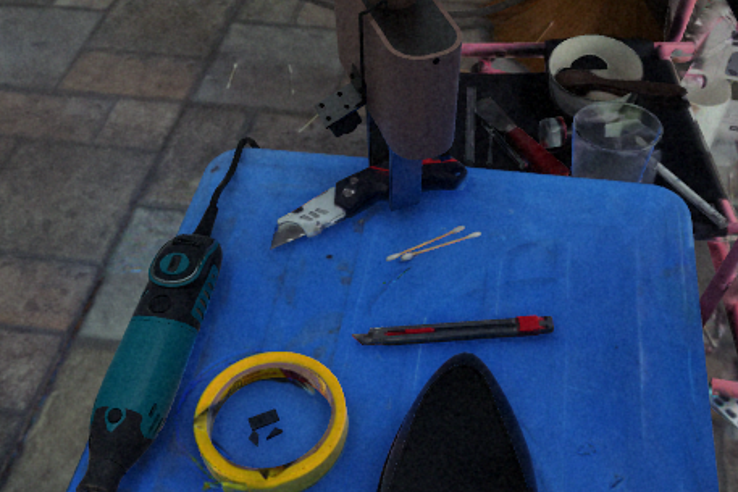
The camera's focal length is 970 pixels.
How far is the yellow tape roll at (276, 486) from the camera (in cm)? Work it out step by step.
Actual size ≈ 9.8 cm
Opposite edges: (197, 444), (345, 407)
Size in pixels = √((345 − 197)² + (444 − 407)²) = 153 px
Distance from the camera = focal length × actual size ÷ size in pixels = 970 × 9.8 ÷ 153 = 62.1 cm
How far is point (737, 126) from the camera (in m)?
1.63
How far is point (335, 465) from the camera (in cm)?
63.6
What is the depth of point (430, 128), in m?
0.68
